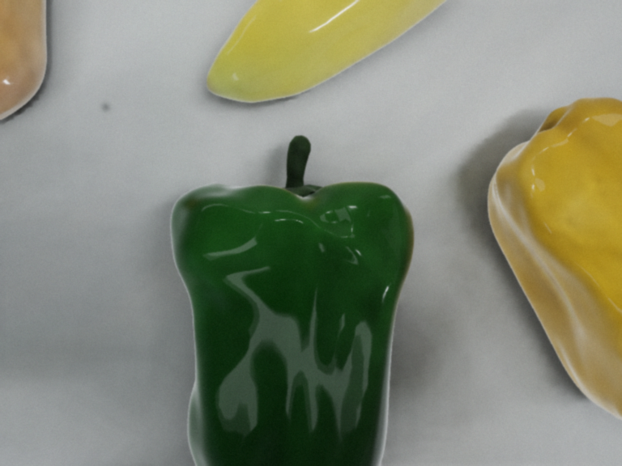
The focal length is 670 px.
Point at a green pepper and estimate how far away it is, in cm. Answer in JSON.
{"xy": [286, 321], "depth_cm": 16.9}
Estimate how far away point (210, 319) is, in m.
0.18
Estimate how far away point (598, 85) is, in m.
0.23
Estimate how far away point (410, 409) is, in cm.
22.5
